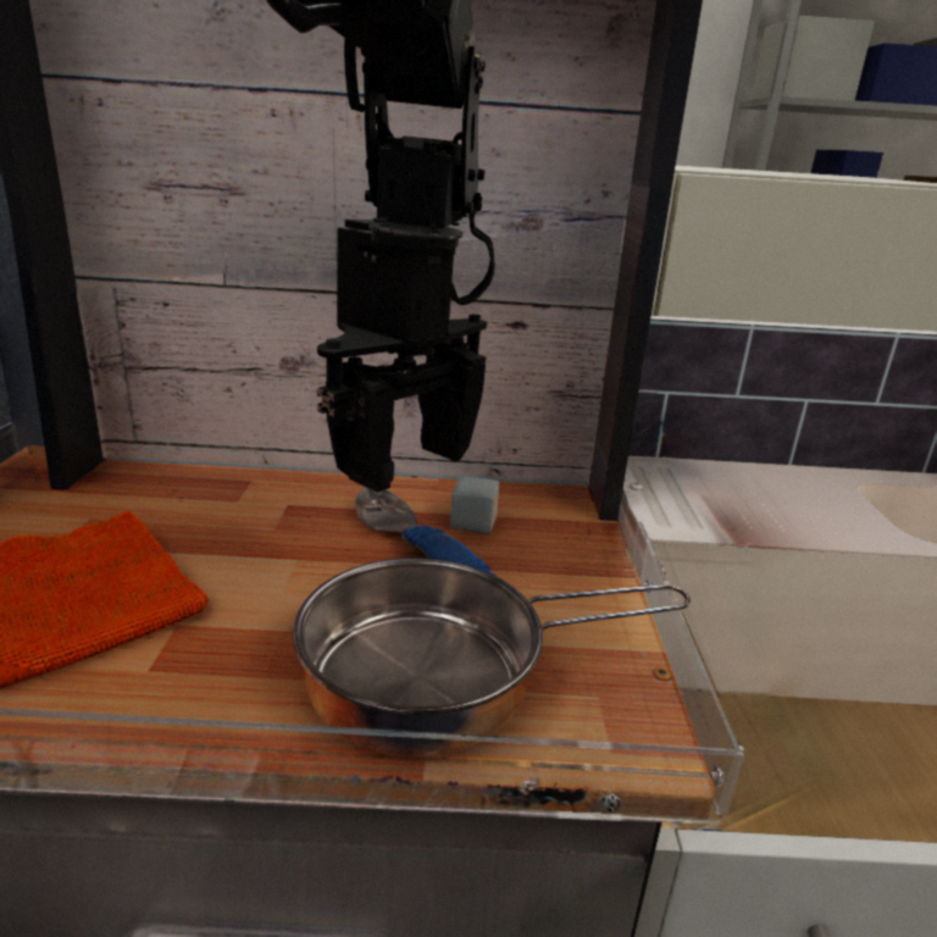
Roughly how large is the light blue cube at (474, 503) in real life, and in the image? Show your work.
True size ≈ 3.2 cm
Edge pixels: (470, 531), (478, 478)
Size in the image = √((478 − 470)² + (531 − 478)²) = 54 px
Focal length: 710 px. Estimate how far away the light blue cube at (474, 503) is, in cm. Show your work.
Depth = focal length × true size / size in the image = 710 × 3.2 / 54 = 42.1 cm
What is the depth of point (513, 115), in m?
0.39
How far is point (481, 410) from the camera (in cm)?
45.8
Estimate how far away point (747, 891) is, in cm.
33.3
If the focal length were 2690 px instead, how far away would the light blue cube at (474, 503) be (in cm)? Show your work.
Depth = focal length × true size / size in the image = 2690 × 3.2 / 54 = 159.4 cm
